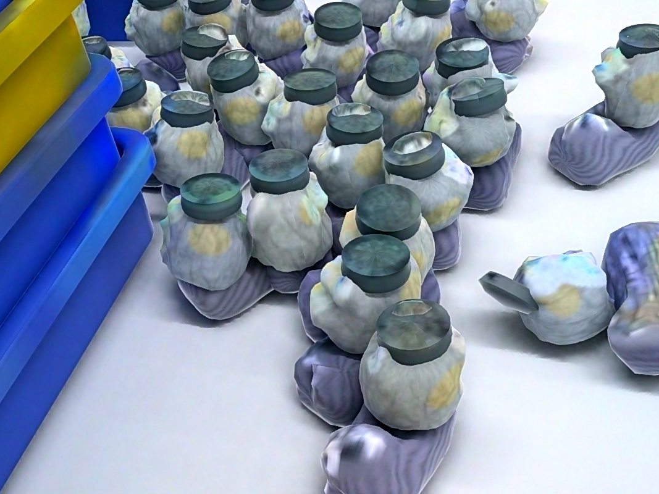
sensor-to-pixel (328, 0) distance (cm): 60.1
pixel (496, 239) distance to camera (cm): 40.6
larger camera distance pixel (436, 320) or pixel (180, 350): pixel (180, 350)
spatial distance pixel (496, 239) to the figurine located at (288, 211) (cm): 11.6
depth of the figurine located at (288, 211) (cm): 35.5
nearer item, pixel (625, 126) vs pixel (572, 486): pixel (572, 486)
sensor-to-pixel (528, 289) distance (cm): 33.6
Euclidean pixel (528, 289)–pixel (436, 320) (cm): 6.3
